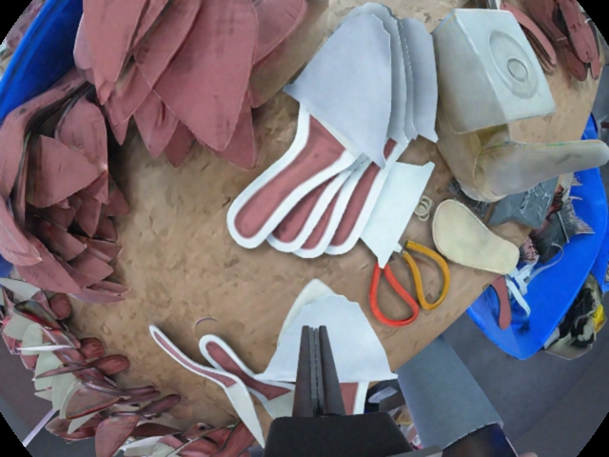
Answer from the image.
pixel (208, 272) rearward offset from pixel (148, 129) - 109 millimeters
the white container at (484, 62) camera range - 126 millimeters
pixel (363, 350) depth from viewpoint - 175 millimeters
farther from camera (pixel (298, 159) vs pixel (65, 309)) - pixel (65, 309)
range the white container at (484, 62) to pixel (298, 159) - 199 millimeters
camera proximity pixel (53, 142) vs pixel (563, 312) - pixel (53, 142)
